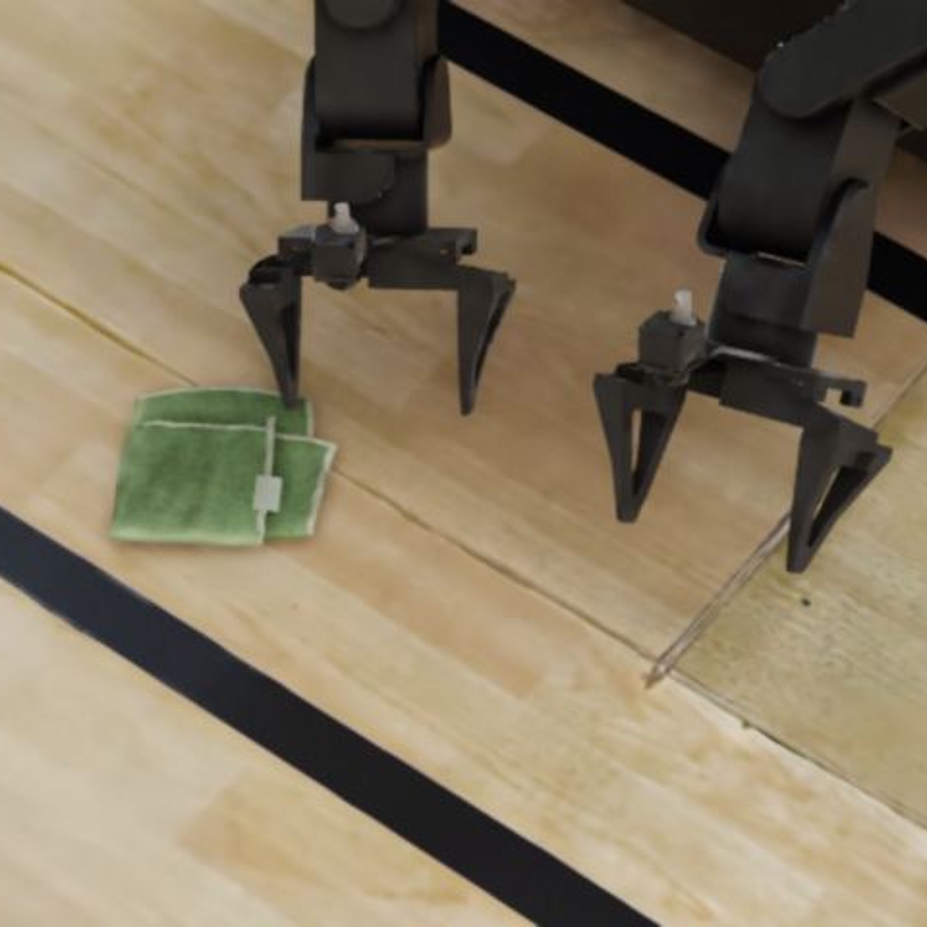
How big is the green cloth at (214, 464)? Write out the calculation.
True span ≈ 11.8 cm
Edges: (119, 461), (328, 469)
Span in the image = √((328 - 119)² + (469 - 461)²) = 209 px
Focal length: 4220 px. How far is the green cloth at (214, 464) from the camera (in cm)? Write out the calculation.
Depth = focal length × true span / span in the image = 4220 × 11.8 / 209 = 238.3 cm
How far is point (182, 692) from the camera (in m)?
2.29
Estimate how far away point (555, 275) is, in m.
2.46
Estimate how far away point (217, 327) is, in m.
2.45
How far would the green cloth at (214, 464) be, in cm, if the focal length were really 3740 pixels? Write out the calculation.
Depth = focal length × true span / span in the image = 3740 × 11.8 / 209 = 211.2 cm
